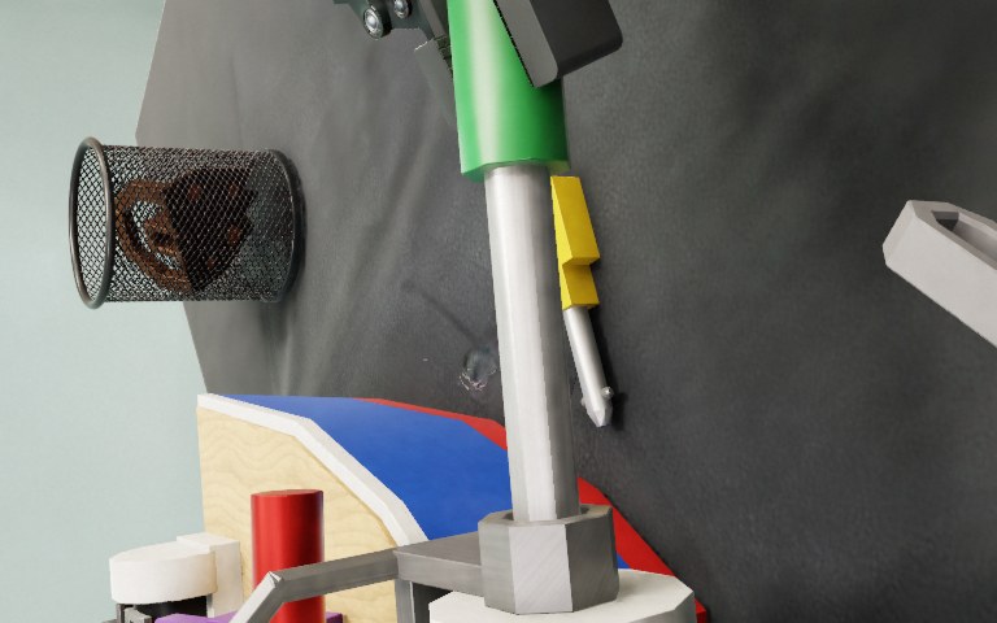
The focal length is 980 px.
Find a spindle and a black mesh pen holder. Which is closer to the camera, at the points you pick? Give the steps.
Spindle: pixel (522, 133), depth ≈ 17.7 cm
Black mesh pen holder: pixel (277, 253), depth ≈ 52.9 cm
Comparison: 17.7 < 52.9
Closer: spindle
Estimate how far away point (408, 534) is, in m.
0.267
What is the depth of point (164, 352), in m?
0.979
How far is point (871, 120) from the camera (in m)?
0.237
